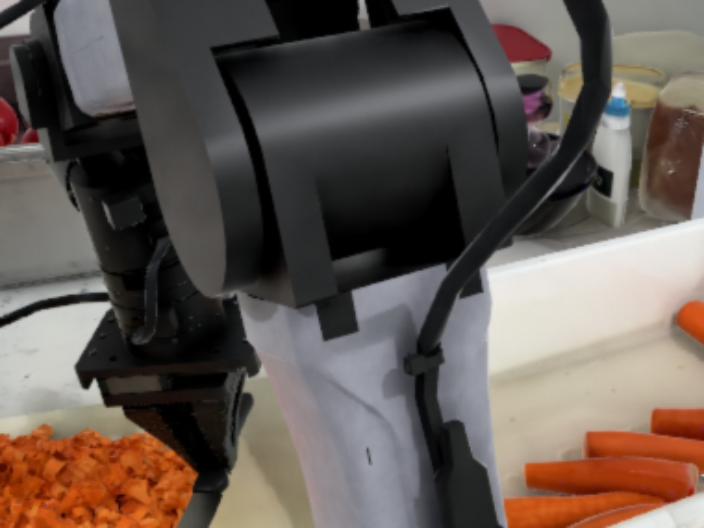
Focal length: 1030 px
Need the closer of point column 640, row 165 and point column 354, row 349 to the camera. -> point column 354, row 349
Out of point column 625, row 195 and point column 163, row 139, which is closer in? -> point column 163, row 139
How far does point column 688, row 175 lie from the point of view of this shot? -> around 99.5 centimeters
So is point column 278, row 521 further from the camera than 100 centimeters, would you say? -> no
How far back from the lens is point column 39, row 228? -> around 91.6 centimeters
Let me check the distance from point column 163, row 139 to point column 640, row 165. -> around 87.5 centimeters
